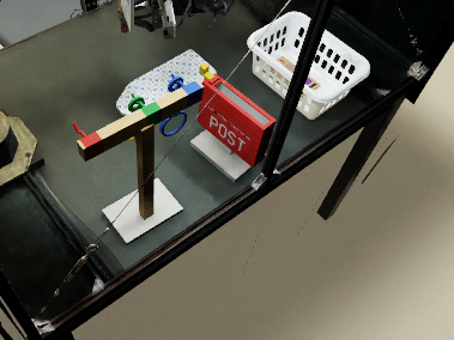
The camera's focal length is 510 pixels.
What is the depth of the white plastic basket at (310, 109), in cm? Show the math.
Actual span ≈ 20.1 cm
Edge pixels: (302, 113), (350, 48)
Span in the image = √((350 - 302)² + (113 - 48)²) = 81 px
Depth = focal length · actual span / span in the image = 510 · 20.1 / 81 = 126.6 cm
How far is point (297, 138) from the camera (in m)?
1.28
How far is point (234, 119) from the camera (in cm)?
110.4
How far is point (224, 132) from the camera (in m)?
1.16
